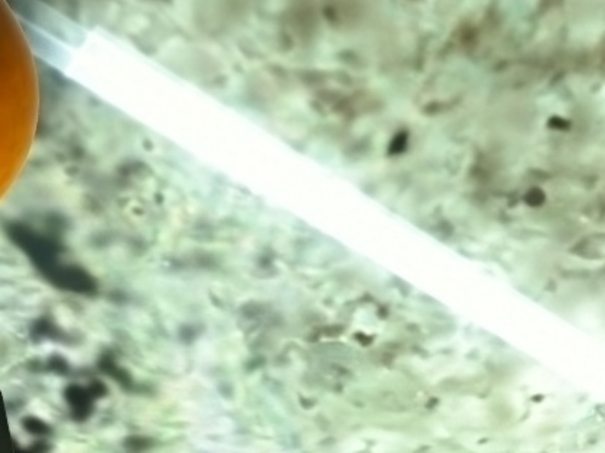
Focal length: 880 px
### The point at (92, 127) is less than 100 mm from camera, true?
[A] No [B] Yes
A

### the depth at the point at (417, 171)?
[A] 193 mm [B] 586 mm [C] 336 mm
A

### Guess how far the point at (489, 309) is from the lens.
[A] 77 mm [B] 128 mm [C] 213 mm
C

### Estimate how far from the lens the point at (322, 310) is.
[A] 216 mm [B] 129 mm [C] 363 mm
A

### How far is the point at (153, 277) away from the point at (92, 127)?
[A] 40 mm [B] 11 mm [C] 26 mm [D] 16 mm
A

